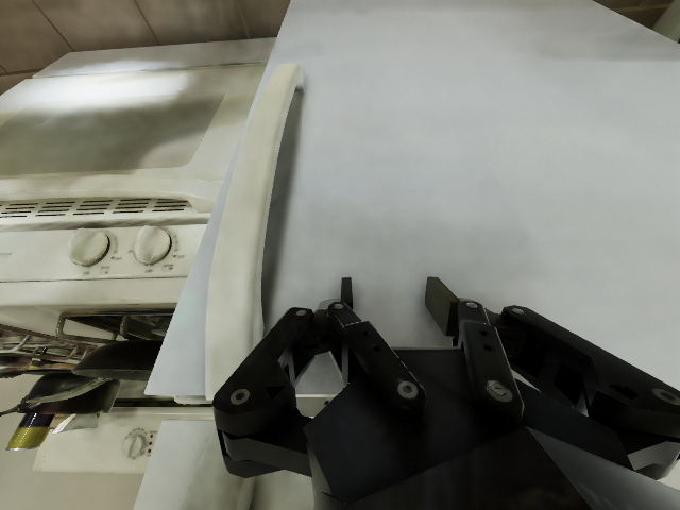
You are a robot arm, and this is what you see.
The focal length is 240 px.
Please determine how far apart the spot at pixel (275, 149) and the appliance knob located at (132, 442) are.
91.7 centimeters.

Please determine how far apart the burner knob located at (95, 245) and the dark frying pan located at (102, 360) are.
15.4 centimeters.

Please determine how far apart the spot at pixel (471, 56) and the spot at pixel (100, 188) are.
59.3 centimeters.

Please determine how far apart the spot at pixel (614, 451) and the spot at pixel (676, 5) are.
138.8 centimeters.

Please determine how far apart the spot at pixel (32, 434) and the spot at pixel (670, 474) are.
100.8 centimeters.

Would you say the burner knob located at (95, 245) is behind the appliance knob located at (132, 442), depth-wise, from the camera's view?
No.

